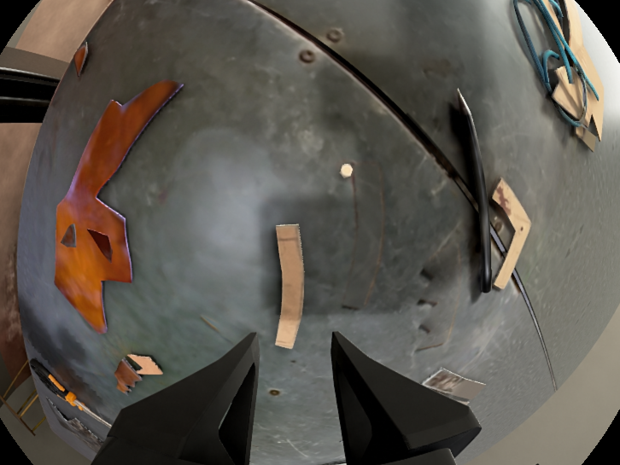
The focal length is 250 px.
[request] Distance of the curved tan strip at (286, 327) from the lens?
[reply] approximately 0.150 m
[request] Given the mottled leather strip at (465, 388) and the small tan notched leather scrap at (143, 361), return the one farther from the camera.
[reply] the mottled leather strip
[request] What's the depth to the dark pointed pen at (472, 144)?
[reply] approximately 0.118 m
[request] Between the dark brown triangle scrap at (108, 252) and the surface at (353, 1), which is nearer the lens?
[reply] the surface at (353, 1)
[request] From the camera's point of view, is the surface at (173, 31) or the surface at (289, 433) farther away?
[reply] the surface at (289, 433)
